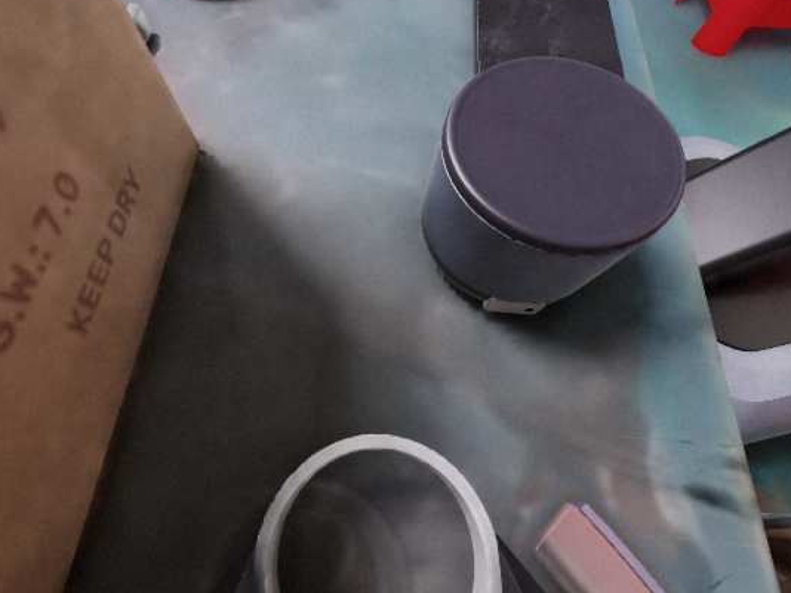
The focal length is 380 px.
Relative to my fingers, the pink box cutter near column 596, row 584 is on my right.
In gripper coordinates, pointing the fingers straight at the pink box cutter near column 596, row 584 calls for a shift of 0.066 m right and 0.029 m down.
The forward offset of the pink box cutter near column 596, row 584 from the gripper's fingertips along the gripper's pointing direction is 0.011 m.
